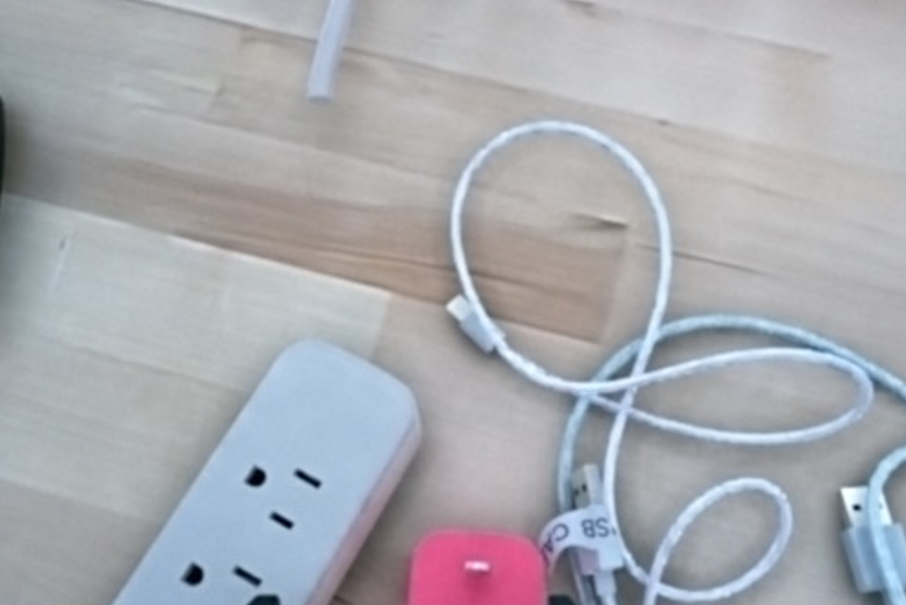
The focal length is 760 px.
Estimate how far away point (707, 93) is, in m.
0.28
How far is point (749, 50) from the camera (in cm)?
28.8
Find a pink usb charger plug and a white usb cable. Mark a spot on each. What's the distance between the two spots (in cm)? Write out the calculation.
Pink usb charger plug: pixel (500, 576), depth: about 18.9 cm
White usb cable: pixel (466, 315), depth: about 24.4 cm
Offset across the image: about 7.0 cm
Depth offset = 24.4 - 18.9 = 5.5 cm
Distance = sqrt(offset across the image^2 + depth offset^2) = sqrt(7.0^2 + 5.5^2) = 8.9 cm
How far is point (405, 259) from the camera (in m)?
0.26
